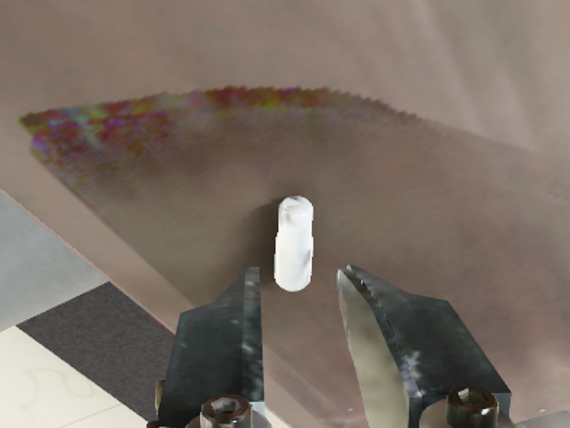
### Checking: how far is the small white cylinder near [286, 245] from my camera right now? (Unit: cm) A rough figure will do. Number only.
14

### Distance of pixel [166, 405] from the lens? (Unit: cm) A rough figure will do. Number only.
7

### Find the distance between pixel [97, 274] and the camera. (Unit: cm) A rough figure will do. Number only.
45

